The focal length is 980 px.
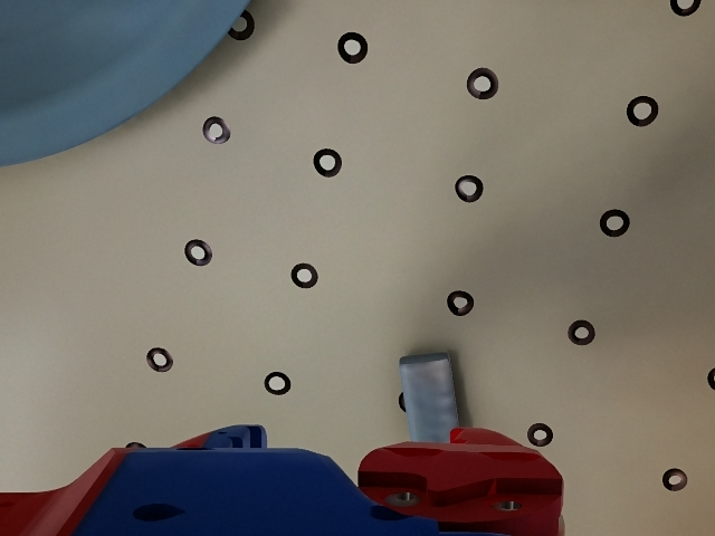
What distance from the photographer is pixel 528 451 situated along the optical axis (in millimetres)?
105

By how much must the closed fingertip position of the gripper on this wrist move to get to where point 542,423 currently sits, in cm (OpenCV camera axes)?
(4.4, 0.4, 4.6)

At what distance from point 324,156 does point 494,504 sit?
0.12 meters

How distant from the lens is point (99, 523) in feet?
0.28

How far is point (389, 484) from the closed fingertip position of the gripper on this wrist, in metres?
0.09

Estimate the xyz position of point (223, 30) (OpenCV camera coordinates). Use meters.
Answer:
(-0.025, -0.044, 0.181)

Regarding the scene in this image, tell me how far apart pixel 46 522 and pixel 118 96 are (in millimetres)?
111

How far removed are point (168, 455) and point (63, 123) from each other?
0.359 feet

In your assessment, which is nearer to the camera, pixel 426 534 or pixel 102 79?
pixel 426 534

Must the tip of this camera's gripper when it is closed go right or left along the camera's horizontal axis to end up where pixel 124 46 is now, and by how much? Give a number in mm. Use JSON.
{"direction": "left", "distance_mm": 44}

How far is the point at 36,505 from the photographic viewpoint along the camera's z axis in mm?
107

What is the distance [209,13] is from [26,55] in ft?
0.14

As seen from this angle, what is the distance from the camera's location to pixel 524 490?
9.4 cm

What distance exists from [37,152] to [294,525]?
0.13 meters

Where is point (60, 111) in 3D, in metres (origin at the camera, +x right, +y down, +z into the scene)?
(-0.058, -0.031, 0.192)

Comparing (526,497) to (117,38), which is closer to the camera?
(526,497)

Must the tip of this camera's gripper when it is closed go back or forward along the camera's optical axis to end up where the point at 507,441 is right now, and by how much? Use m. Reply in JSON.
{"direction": "back", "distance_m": 0.022}

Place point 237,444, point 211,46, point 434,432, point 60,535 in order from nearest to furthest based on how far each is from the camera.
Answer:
point 60,535, point 237,444, point 211,46, point 434,432

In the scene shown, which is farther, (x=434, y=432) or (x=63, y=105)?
(x=434, y=432)

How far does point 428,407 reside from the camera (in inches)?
8.73

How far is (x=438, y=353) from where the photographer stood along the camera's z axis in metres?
0.22

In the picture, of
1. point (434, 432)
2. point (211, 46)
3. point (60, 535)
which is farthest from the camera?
point (434, 432)

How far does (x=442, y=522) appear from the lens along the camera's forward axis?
3.47 inches

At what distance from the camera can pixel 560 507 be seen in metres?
0.09

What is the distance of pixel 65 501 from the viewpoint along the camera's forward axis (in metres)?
0.10

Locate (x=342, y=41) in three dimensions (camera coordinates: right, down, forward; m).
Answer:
(-0.003, -0.046, 0.197)
